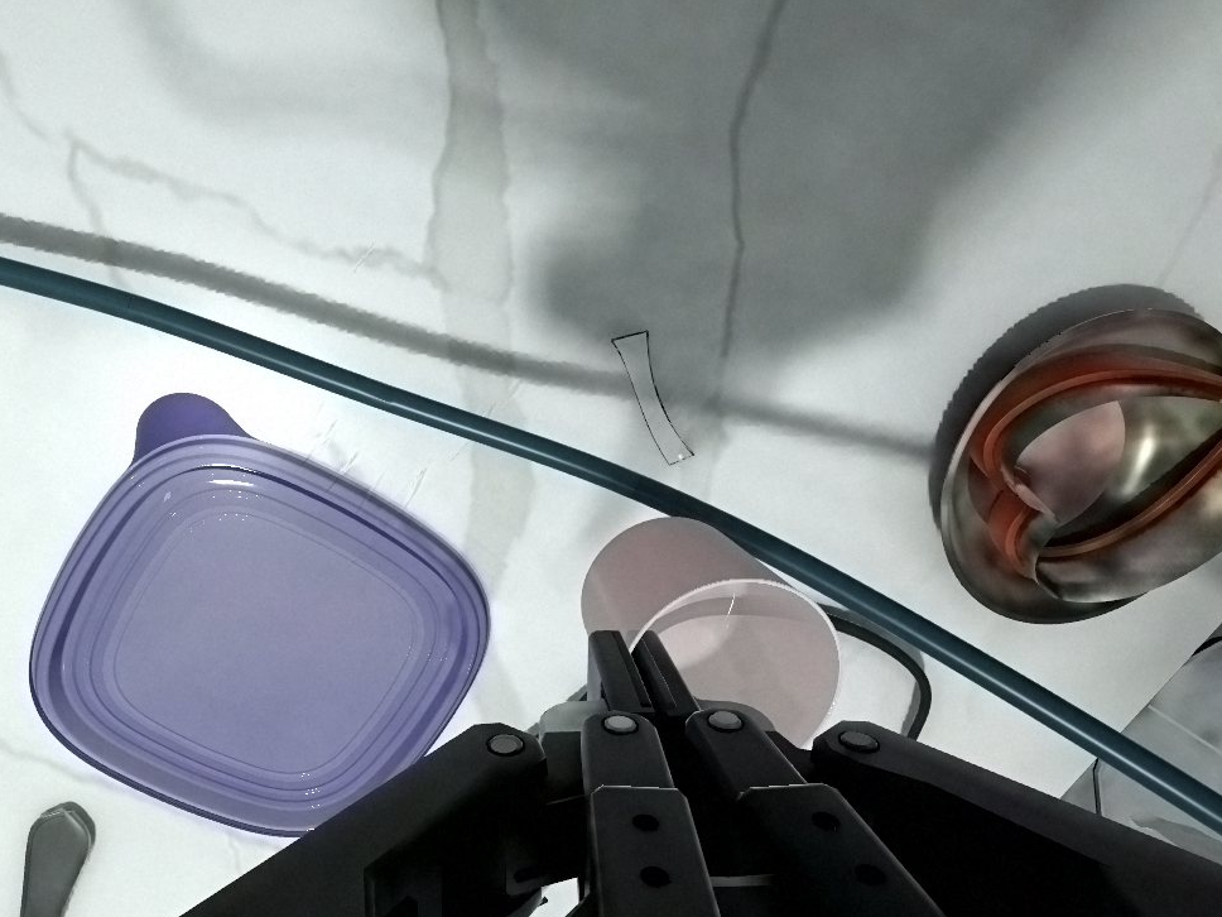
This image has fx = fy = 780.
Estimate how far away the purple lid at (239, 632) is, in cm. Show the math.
True size ≈ 16.8 cm
Endpoints: (75, 540), (434, 743)
Size in pixels = √((434 - 75)² + (743 - 540)²) = 412 px
Depth = focal length × true size / size in pixels = 780 × 16.8 / 412 = 31.8 cm
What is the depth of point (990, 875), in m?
0.101
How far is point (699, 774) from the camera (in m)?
0.115
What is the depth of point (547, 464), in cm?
25.4
